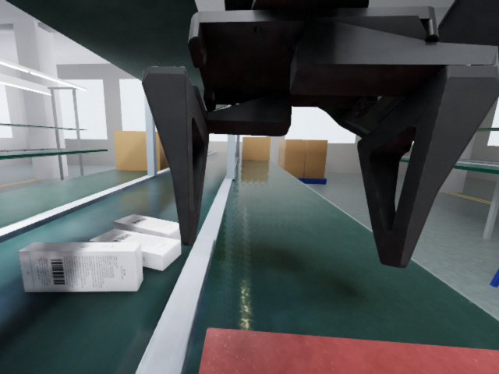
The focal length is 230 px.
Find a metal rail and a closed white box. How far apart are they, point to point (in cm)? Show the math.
Metal rail: at (168, 361), depth ~ 21.6 cm
Closed white box: at (93, 272), depth ~ 32.2 cm
Difference across the image ~ 13.5 cm
Depth difference = 32.2 - 21.6 = 10.6 cm
Straight-line distance = sqrt(difference across the image**2 + depth difference**2) = sqrt(13.5**2 + 10.6**2) = 17.2 cm
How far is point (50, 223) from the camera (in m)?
0.589
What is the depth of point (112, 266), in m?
0.321
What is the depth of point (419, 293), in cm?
33.1
